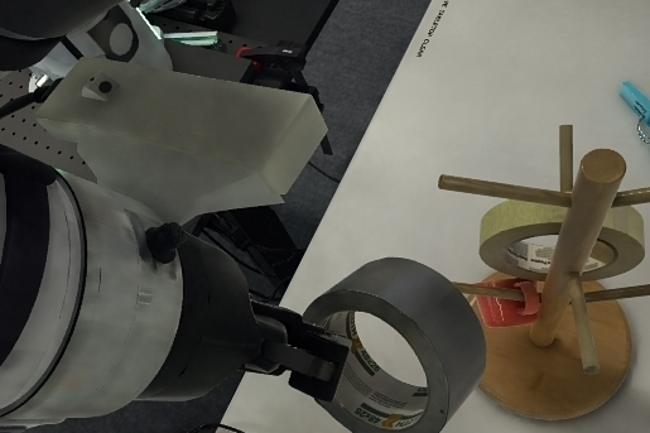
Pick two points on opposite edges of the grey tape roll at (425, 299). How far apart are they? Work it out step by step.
True size ≈ 11.2 cm
Edge pixels: (332, 416), (451, 281)
Size in the image = √((451 − 332)² + (416 − 281)²) = 180 px
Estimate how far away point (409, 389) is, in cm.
39.9
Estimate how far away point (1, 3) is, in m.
0.156
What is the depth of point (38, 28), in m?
0.171
